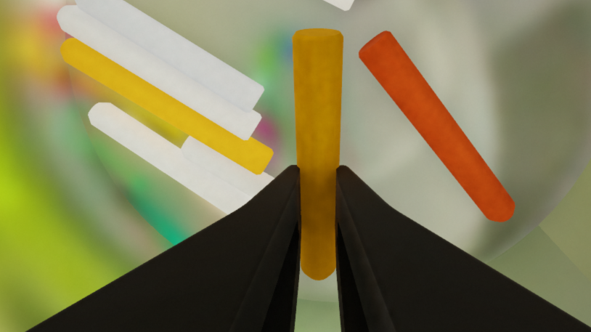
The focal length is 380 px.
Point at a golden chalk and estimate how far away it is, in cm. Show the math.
Location: (159, 106)
Endpoints: (62, 44), (267, 164)
Apparent size = √((267 - 62)² + (164 - 44)²) = 238 px
Physical size ≈ 6.8 cm
Depth = focal length × physical size / apparent size = 380 × 6.8 / 238 = 10.9 cm
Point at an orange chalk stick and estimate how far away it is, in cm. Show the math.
Location: (481, 185)
Endpoints: (425, 140), (453, 119)
Apparent size = √((453 - 425)² + (140 - 119)²) = 35 px
Physical size ≈ 1.0 cm
Depth = focal length × physical size / apparent size = 380 × 1.0 / 35 = 10.9 cm
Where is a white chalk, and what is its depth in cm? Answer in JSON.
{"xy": [188, 59], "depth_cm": 10.6}
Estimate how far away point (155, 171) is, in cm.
12.9
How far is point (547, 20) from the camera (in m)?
0.106
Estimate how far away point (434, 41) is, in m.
0.110
